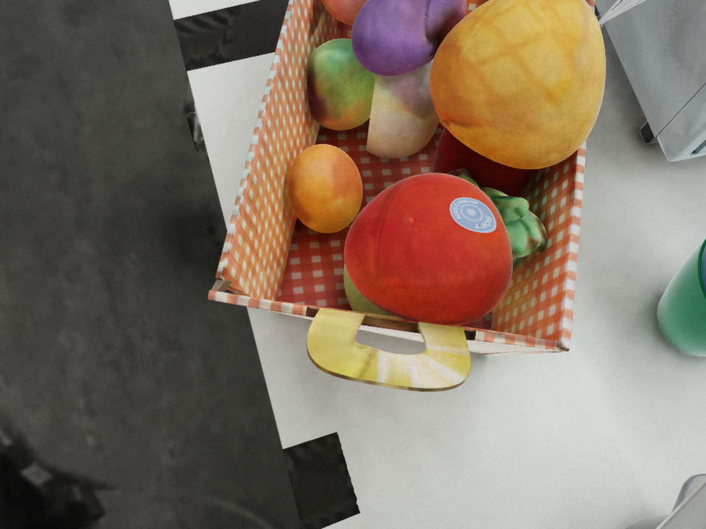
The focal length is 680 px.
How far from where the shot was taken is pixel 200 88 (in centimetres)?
49.1

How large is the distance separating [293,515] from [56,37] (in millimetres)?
1053

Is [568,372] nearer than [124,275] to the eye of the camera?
Yes

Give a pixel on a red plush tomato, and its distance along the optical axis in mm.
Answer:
(415,228), 311 mm

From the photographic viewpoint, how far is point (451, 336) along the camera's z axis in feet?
1.084

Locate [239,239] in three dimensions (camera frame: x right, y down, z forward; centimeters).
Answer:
(-5.8, -1.3, 35.3)

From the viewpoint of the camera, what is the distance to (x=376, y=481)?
0.400m

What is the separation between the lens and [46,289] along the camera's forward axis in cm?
122.1

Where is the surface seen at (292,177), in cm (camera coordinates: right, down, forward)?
(-3.6, -5.2, 40.5)

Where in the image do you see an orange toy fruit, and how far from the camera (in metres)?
(321,170), 0.391 metres

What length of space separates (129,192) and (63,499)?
549mm

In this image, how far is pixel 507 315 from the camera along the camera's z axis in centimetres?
40.7

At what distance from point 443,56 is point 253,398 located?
922 mm

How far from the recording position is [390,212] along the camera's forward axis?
319 mm

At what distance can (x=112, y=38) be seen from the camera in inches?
55.92

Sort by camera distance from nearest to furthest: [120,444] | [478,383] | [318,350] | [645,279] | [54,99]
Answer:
[318,350], [478,383], [645,279], [120,444], [54,99]

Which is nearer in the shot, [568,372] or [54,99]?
[568,372]

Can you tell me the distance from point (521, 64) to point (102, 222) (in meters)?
1.095

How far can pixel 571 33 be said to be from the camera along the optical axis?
322mm
